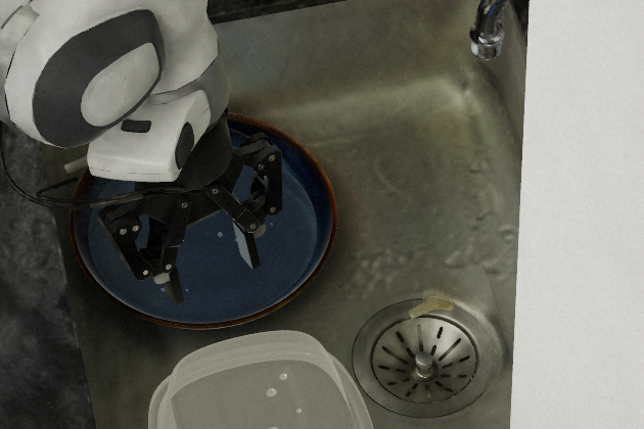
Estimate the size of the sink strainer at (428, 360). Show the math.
Real size ≈ 8.3 cm
Opposite edges: (372, 360), (476, 360)
Size in the image = 476 - 372 = 104 px
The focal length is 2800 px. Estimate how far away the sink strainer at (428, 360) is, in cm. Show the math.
Depth = focal length × real size / size in the image = 2800 × 8.3 / 104 = 223.5 cm
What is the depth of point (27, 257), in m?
2.119
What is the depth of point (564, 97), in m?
1.147
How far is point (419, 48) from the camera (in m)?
2.340
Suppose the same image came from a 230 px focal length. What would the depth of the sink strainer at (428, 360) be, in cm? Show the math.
Depth = focal length × real size / size in the image = 230 × 8.3 / 104 = 18.4 cm
